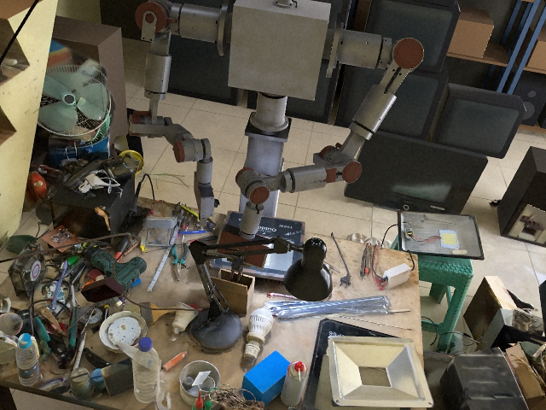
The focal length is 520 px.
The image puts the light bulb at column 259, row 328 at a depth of 1.49 metres.
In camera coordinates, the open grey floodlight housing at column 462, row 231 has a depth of 2.31 metres.
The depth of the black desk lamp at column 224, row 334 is 1.50 metres.
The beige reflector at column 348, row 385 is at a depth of 1.42 metres.
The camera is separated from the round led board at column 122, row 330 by 1.47 metres.
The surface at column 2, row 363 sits 1.35 metres from the camera.
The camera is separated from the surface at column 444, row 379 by 1.67 metres.
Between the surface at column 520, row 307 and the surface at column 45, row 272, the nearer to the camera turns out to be the surface at column 45, row 272.
